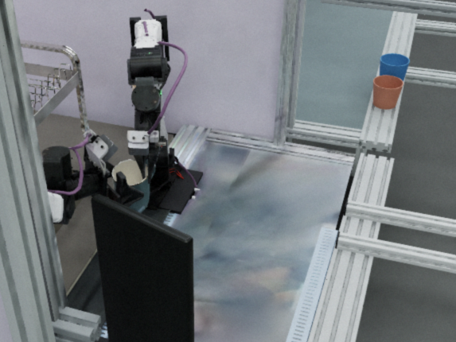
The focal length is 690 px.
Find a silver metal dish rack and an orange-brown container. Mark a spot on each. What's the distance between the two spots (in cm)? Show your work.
Silver metal dish rack: pixel (76, 79), depth ≈ 157.6 cm
Orange-brown container: pixel (384, 88), depth ≈ 203.4 cm
Offset across the image ≈ 86.4 cm
Depth offset = 203.4 - 157.6 = 45.8 cm
Distance = sqrt(offset across the image^2 + depth offset^2) = sqrt(86.4^2 + 45.8^2) = 97.8 cm
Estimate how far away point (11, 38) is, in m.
0.535
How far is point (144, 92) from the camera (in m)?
1.396
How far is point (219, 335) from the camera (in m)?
1.415
